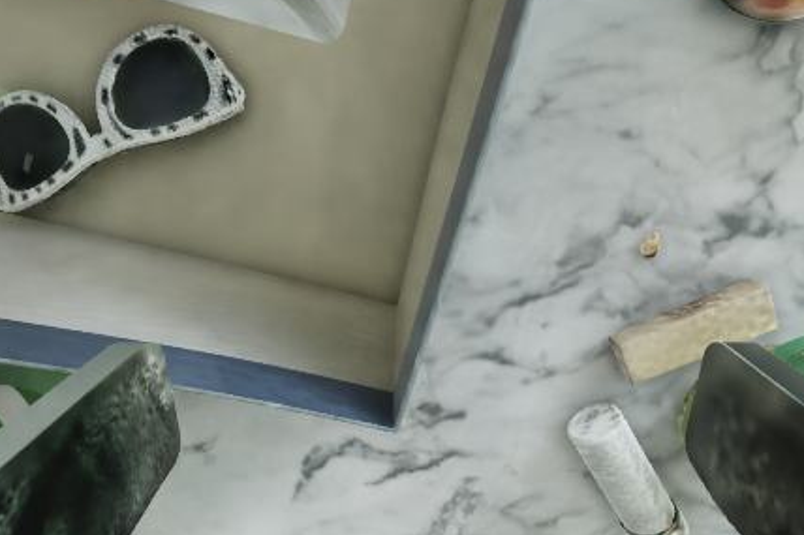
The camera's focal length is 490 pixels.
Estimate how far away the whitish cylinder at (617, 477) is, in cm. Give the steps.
Physical span ≈ 2.8 cm
Endpoints: (601, 487), (647, 460)
Span in pixels = √((647 − 601)² + (487 − 460)²) = 53 px
Depth = focal length × physical span / span in pixels = 490 × 2.8 / 53 = 25.9 cm
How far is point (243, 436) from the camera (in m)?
0.278
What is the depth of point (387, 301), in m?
0.251
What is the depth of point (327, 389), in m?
0.153
